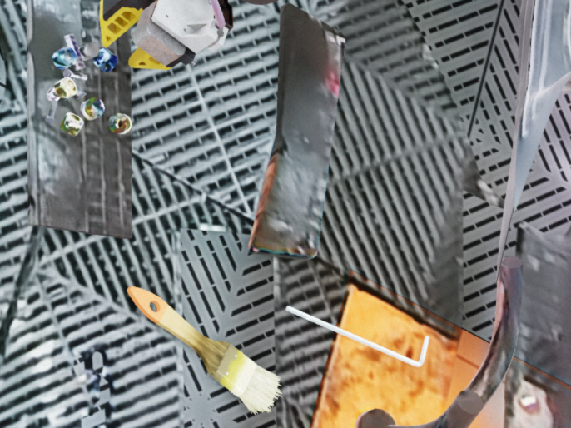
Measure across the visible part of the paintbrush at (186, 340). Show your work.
True size ≈ 15.8 cm
Opposite edges: (136, 306), (273, 400)
Size in the image = √((273 - 136)² + (400 - 306)²) = 166 px
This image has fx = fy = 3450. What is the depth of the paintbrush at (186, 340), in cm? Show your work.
Depth = focal length · true size / size in the image = 3450 · 15.8 / 166 = 328.4 cm
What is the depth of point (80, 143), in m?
3.107
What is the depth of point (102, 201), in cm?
310.7
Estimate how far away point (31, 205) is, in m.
3.060
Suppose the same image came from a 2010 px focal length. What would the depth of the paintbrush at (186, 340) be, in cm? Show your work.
Depth = focal length · true size / size in the image = 2010 · 15.8 / 166 = 191.3 cm
